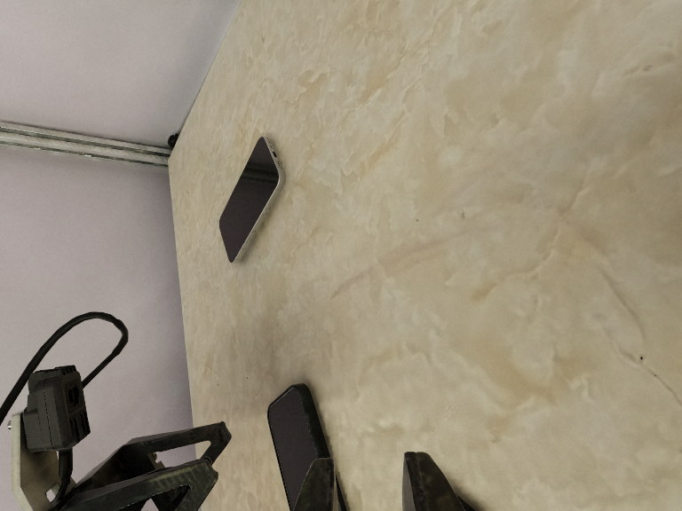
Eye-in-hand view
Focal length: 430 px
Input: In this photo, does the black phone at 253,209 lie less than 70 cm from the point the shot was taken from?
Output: yes
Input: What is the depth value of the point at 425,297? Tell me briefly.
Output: About 27.9 cm from the camera.
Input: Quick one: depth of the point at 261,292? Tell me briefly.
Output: Estimated at 47.1 cm.
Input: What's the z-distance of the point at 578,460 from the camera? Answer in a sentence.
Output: It's 20.1 cm away.
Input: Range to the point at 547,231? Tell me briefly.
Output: About 21.6 cm.
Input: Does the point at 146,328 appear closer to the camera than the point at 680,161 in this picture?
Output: no
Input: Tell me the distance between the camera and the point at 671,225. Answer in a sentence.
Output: It's 17.4 cm away.
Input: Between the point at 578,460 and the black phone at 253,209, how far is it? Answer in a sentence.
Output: The distance is about 36.8 cm.
